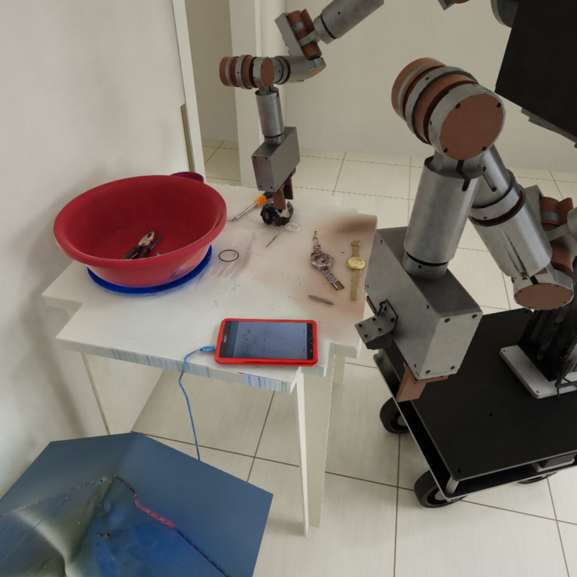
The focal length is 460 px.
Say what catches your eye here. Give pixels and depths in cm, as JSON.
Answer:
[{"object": "red plastic basin", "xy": [102, 213], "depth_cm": 107.7}, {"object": "black sport watch", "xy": [268, 217], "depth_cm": 116.9}, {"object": "tablet", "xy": [245, 333], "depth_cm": 86.6}, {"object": "silver watch", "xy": [324, 260], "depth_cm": 105.7}, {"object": "gold watch", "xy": [353, 264], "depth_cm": 104.5}, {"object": "brown handled pliers", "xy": [143, 248], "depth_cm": 105.5}]

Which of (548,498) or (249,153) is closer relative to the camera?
(548,498)

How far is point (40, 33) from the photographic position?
3.002ft

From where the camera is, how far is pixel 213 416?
1.59 m

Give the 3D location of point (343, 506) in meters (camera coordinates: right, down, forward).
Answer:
(0.161, 0.644, 1.355)

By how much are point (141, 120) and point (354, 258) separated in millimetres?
763

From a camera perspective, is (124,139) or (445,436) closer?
(445,436)

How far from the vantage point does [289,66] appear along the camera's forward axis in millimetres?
1005

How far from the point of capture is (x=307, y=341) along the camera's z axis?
0.85 metres

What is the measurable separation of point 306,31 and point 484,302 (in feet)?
4.68

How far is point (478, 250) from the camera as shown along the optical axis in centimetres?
235.9

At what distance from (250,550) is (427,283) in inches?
28.16

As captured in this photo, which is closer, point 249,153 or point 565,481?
point 565,481

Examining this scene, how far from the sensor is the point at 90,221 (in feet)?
3.44

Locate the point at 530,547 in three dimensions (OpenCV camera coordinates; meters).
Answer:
(0.671, 0.718, 1.273)

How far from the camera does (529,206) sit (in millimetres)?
460

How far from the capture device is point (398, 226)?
8.305ft

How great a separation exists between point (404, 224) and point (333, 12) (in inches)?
63.81
